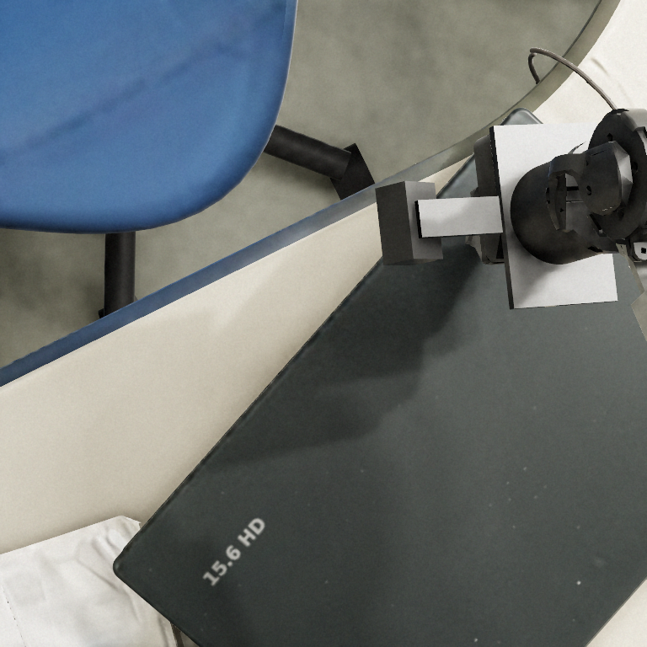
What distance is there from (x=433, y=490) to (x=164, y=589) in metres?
0.175

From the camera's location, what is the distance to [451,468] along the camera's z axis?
1109 millimetres

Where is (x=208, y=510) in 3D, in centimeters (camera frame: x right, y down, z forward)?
(-7.0, 11.4, 110.0)

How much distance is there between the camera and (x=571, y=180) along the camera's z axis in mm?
935

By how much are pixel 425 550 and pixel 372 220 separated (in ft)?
0.714

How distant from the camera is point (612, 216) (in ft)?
2.910

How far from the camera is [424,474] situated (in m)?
1.108

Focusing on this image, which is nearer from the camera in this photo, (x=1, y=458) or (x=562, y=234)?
(x=562, y=234)

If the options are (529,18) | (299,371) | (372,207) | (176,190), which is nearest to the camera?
(299,371)

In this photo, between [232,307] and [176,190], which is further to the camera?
[176,190]

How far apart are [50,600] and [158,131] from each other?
41.0 centimetres

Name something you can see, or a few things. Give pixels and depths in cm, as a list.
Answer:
- cable (589, 79): 114.5 cm

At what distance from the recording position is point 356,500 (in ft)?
3.630

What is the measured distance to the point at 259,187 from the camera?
1919 mm

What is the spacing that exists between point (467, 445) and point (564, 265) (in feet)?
0.517

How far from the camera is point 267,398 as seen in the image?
1.098 meters

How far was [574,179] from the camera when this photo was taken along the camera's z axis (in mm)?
936

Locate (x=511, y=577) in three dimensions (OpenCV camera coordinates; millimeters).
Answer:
(117, 158, 1117)
